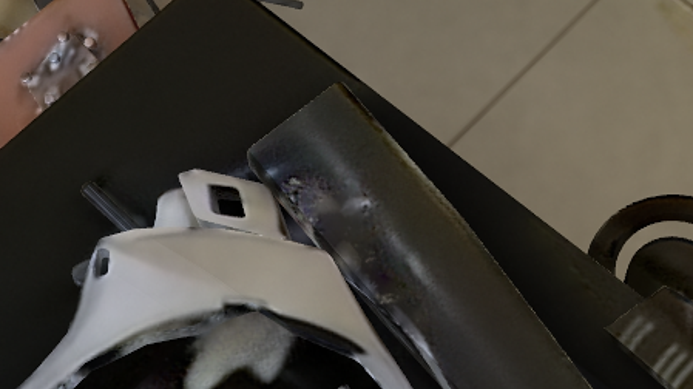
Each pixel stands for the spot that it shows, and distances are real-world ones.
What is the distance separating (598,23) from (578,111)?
0.107 meters

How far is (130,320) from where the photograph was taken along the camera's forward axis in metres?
0.502

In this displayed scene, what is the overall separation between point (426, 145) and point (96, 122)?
12.6cm

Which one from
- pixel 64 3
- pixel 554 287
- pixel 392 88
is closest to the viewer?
pixel 554 287

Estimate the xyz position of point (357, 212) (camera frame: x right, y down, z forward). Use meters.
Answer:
(0.004, 0.006, 0.545)

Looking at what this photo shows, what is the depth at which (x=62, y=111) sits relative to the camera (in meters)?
0.581

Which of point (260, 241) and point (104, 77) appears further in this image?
point (104, 77)

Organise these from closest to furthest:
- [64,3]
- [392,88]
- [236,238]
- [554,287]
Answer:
1. [236,238]
2. [554,287]
3. [64,3]
4. [392,88]

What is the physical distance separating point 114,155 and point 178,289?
0.291 feet

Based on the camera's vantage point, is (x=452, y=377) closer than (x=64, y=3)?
Yes

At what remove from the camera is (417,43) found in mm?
1564

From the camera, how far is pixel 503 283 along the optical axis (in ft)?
1.752

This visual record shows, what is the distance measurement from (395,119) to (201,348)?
0.382 ft

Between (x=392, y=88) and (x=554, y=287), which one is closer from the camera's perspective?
(x=554, y=287)

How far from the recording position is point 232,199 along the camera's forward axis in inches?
21.96

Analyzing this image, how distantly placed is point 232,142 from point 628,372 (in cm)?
17.0

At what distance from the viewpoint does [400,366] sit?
0.539 m

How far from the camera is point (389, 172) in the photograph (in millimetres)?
552

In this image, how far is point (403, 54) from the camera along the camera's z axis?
1.559 m

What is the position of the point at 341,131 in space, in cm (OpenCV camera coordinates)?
(-0.2, -2.3, 55.9)

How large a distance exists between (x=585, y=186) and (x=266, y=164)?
3.200 feet

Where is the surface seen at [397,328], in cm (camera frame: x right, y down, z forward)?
(1.8, 4.7, 53.0)

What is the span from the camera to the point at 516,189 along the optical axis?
149.2 centimetres
